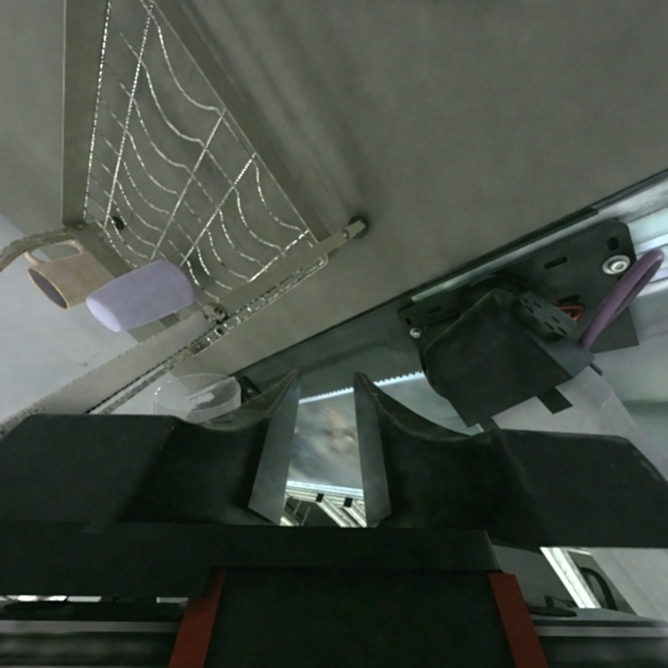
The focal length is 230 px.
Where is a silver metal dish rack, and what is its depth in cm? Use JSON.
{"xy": [77, 163], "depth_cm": 29.8}
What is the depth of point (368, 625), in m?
0.021
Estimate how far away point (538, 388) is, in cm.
12.4
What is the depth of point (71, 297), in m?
0.437
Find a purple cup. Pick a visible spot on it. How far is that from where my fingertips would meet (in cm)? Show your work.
Where the fingertips would meet: pixel (327, 369), depth ~ 14.0 cm
Purple cup: pixel (129, 304), depth ~ 30.3 cm
Forward = object depth - fingertip depth = 30.3 - 14.0 = 16.3 cm
Right of the fingertips ~ -26.3 cm
Down from the fingertips ~ -5.9 cm
Total distance = sqrt(forward**2 + right**2 + down**2) = sqrt(16.3**2 + (-26.3)**2 + (-5.9)**2) = 31.5 cm
